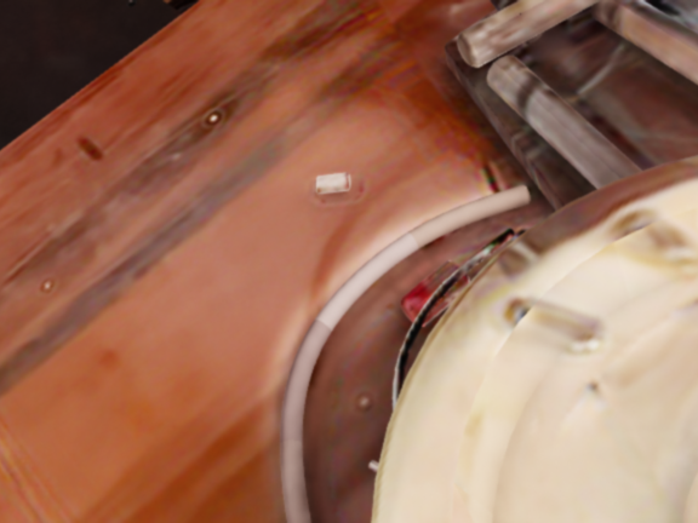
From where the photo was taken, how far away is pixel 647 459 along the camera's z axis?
20.5cm

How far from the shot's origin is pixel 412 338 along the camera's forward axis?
0.26 m

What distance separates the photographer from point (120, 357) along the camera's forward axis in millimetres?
290

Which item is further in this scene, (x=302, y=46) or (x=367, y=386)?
(x=302, y=46)

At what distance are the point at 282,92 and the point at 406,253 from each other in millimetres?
84

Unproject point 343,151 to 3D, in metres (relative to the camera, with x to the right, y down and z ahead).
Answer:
(-0.002, -0.034, 0.317)

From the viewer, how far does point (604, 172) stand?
0.877 ft

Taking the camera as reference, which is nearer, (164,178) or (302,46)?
(164,178)

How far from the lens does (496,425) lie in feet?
0.69

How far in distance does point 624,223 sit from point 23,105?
0.74 meters

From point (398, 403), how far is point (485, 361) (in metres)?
0.02

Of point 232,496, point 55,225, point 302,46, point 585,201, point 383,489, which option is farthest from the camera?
point 302,46

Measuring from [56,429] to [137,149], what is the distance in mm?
102

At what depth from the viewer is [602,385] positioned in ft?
0.71

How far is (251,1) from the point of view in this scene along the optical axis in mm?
368

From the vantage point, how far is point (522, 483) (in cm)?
20.7

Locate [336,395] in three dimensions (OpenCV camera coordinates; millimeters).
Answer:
(-3, 35, 269)
